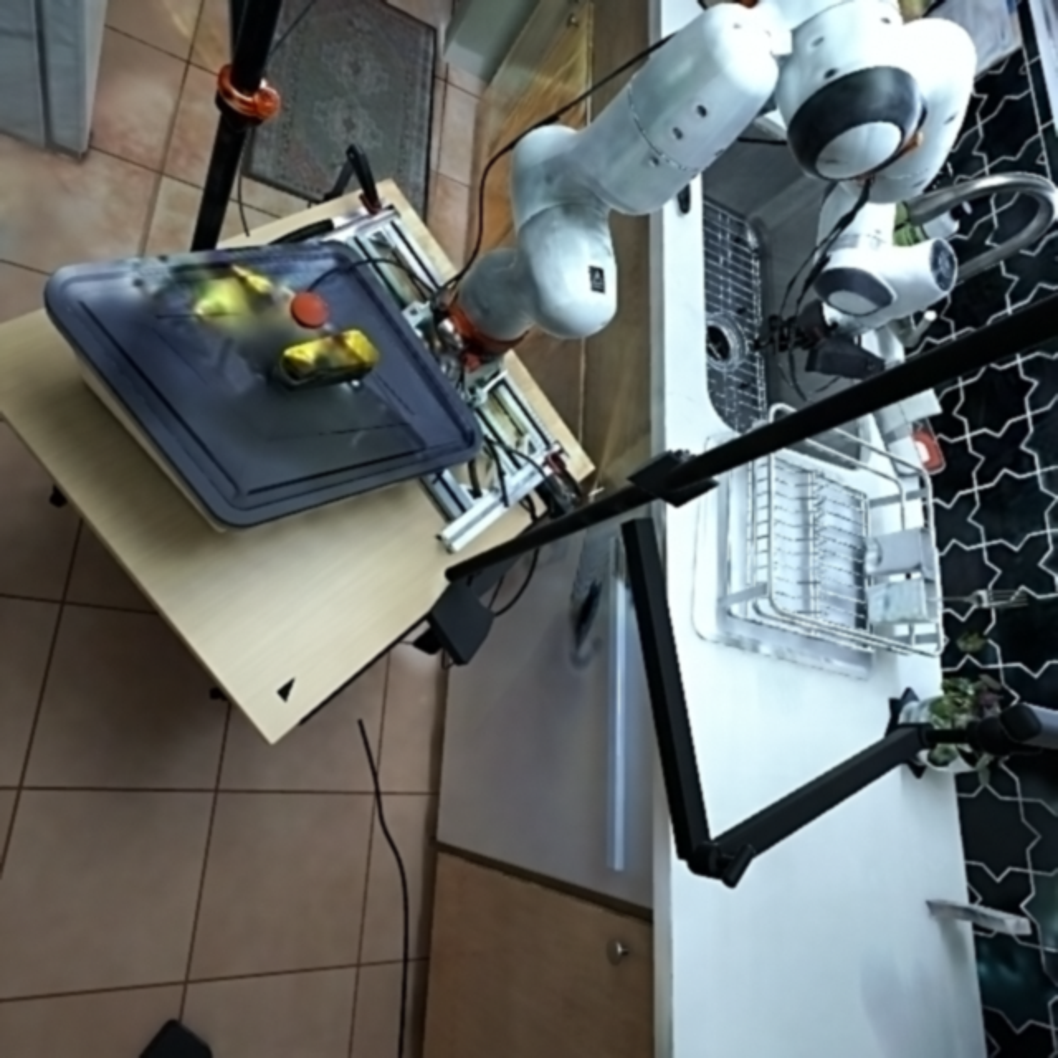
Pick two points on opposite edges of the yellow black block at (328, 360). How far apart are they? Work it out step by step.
Real span: about 11.7 cm
Edges: (272, 372), (376, 351)
Span in the image = sqrt((376 - 272)^2 + (372 - 351)^2) = 106 px
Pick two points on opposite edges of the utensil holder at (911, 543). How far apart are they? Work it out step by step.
Real span: about 15.4 cm
Edges: (900, 531), (906, 624)
Span in the image = sqrt((906 - 900)^2 + (624 - 531)^2) = 93 px
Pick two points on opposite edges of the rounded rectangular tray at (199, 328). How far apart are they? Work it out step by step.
Real span: about 36.5 cm
Edges: (112, 412), (408, 321)
Span in the image = sqrt((408 - 112)^2 + (412 - 321)^2) = 310 px
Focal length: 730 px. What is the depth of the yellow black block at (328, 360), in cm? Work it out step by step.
Depth = focal length * real span / span in the image = 730 * 11.7 / 106 = 80.6 cm
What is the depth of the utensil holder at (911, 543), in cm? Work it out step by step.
Depth = focal length * real span / span in the image = 730 * 15.4 / 93 = 120.9 cm
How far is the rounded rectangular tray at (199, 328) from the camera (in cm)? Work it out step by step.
Depth = focal length * real span / span in the image = 730 * 36.5 / 310 = 86.0 cm
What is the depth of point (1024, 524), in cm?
125.6
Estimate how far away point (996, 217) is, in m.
1.402
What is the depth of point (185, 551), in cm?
92.5
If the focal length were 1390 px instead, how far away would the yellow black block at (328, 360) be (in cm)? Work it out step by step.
Depth = focal length * real span / span in the image = 1390 * 11.7 / 106 = 153.4 cm
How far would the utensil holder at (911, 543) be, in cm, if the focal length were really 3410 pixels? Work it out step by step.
Depth = focal length * real span / span in the image = 3410 * 15.4 / 93 = 564.7 cm
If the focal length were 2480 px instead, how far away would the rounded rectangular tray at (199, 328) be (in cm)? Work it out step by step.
Depth = focal length * real span / span in the image = 2480 * 36.5 / 310 = 292.0 cm
